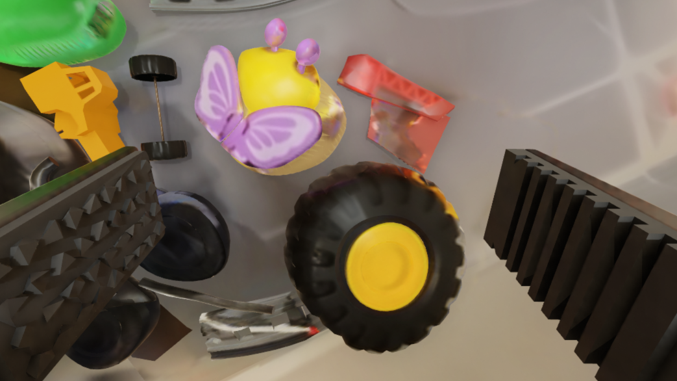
### How broad is the large black tyre at 408,264? Tell me briefly.
8.5 cm, roughly.

### Where along the depth axis is the large black tyre at 408,264, counting from the camera? Tell me briefly.
That's 13.1 cm.

### distance from the green rounded toy at 59,16 to the large black tyre at 408,264? Tell me briefly.
Approximately 17.0 cm.

### What depth would a depth sensor at the camera report for the butterfly toy at 258,105? Tell me briefly.
That's 11.9 cm.

